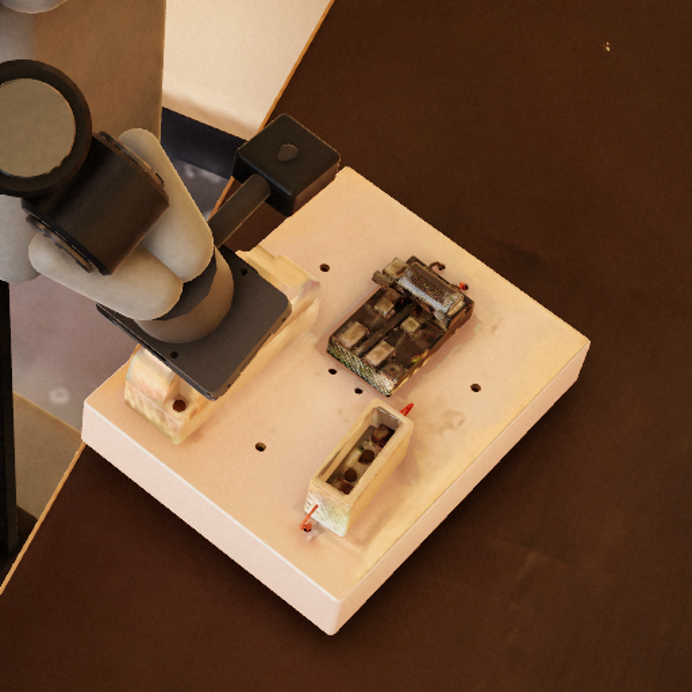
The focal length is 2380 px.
Is the distance from the camera to pixel (293, 272) greater than the distance to pixel (47, 191)?
Yep.
From where this photo was taken, how far away is pixel (83, 168)?
1.14 metres.
Can you tell how far pixel (625, 84) is from the camera?
1.62 metres.
